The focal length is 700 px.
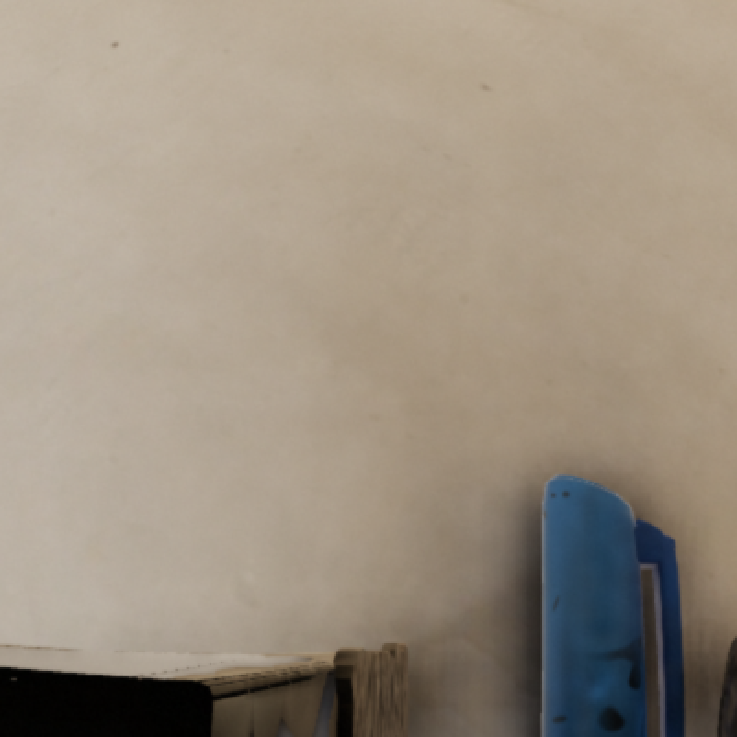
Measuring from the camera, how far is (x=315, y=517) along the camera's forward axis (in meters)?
0.09

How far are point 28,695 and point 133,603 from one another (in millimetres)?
60

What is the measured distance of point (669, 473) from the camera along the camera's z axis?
0.312 ft

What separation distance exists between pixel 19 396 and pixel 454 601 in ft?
0.23

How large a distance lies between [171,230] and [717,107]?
0.366 feet

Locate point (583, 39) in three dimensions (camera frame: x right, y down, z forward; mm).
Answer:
(44, -72, 135)

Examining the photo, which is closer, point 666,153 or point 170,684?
point 170,684

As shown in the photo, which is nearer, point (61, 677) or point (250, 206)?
point (61, 677)

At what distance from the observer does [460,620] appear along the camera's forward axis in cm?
8.6

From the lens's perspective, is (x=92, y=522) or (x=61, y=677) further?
(x=92, y=522)

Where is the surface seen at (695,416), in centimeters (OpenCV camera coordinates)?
(5.0, 0.6, 9.9)

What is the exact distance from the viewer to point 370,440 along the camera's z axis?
9.6 cm

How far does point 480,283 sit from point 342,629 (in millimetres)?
55

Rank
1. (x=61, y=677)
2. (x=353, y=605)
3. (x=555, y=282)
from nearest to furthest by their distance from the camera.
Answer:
(x=61, y=677) → (x=353, y=605) → (x=555, y=282)

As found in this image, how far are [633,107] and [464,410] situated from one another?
7.6 centimetres

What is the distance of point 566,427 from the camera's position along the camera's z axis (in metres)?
0.10

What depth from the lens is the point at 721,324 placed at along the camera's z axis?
106 millimetres

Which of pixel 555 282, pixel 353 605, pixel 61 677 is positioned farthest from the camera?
pixel 555 282

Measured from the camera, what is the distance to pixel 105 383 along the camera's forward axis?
0.322 ft

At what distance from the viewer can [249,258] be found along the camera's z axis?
0.11m

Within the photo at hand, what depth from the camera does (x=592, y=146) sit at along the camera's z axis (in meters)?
0.12

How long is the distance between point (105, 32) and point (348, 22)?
0.05 metres

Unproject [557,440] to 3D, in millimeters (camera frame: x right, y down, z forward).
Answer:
(27, 10, 97)
